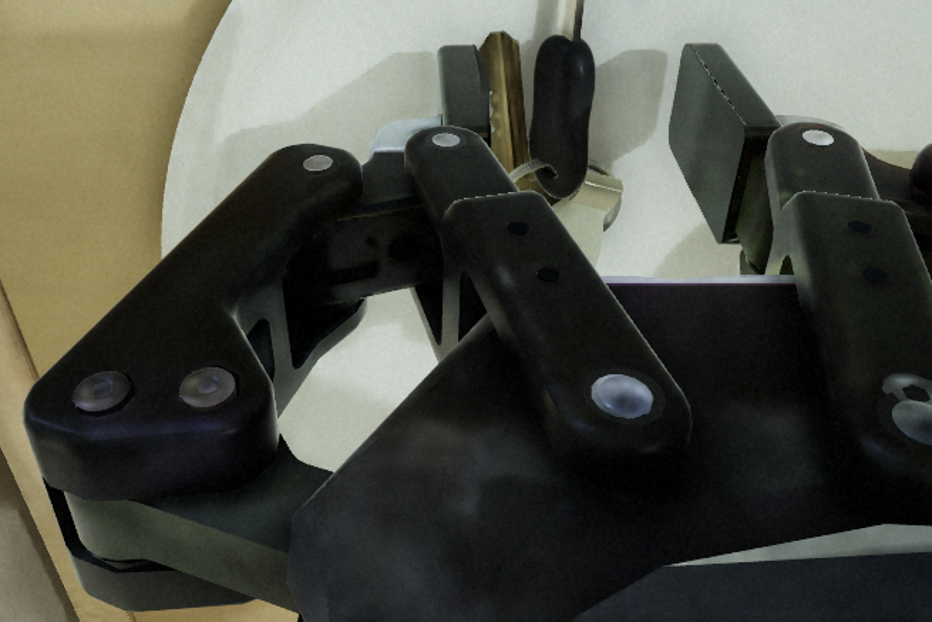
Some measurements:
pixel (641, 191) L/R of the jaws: Right.
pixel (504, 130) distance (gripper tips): 1.9 centimetres.
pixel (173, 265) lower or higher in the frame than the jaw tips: Lower.
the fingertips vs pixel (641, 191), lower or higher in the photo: Higher.
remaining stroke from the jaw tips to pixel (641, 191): 0.7 centimetres.
